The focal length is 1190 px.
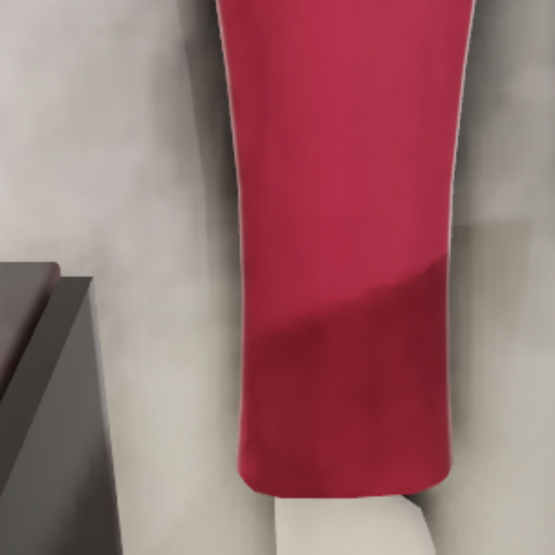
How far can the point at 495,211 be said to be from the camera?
91 millimetres

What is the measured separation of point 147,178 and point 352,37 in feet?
0.071

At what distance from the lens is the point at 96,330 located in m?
0.074

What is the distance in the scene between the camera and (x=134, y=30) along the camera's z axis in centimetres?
8.6

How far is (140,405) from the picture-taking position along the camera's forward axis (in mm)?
101

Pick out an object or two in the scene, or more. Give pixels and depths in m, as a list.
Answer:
- red handled knife (369, 79): 0.079 m

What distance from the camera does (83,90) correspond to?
88 mm

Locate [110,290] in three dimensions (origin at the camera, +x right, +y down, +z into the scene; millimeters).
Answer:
(-13, 1, 96)

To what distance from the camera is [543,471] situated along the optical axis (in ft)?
0.336

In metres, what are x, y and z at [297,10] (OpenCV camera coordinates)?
(0.001, -0.017, 0.077)

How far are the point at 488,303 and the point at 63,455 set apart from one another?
0.042m

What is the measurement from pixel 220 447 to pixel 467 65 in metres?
0.039

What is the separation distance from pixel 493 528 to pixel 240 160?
44mm

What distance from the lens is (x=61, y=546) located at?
64 mm

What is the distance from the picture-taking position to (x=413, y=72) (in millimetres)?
79
